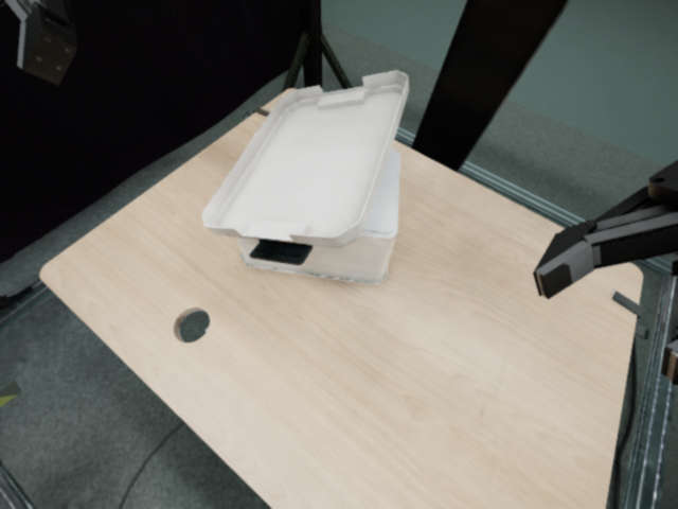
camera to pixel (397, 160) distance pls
35.7cm
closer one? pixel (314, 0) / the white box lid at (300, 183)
the white box lid at (300, 183)
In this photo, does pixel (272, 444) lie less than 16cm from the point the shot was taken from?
no
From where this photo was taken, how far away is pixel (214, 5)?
120.3cm
